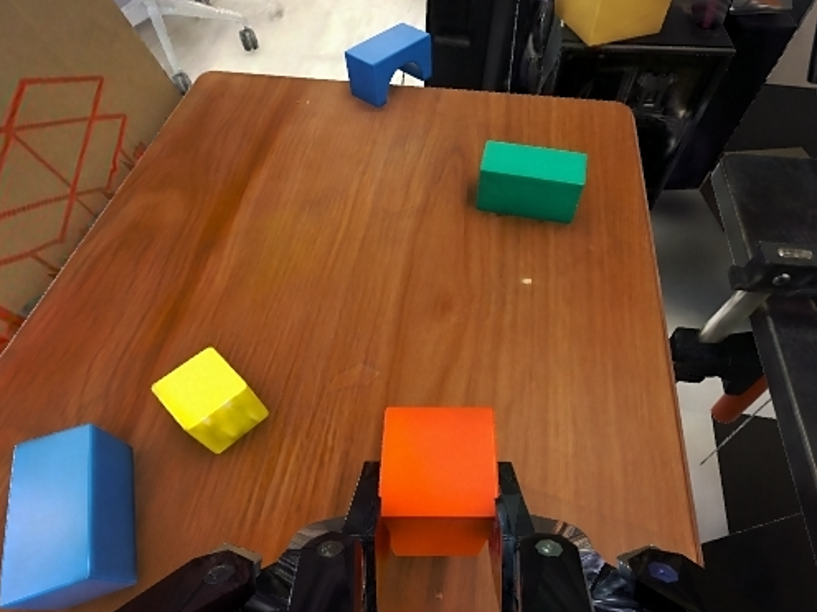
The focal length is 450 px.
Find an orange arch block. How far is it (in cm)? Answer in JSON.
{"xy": [446, 513], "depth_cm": 10.5}
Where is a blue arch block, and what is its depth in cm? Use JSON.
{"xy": [406, 48], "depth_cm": 31.8}
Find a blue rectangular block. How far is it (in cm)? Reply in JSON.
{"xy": [83, 502], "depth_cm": 16.1}
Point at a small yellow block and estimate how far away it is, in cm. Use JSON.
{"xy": [208, 418], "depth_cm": 17.8}
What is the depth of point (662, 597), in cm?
7.3
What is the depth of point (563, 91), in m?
1.044
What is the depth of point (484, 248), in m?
0.263
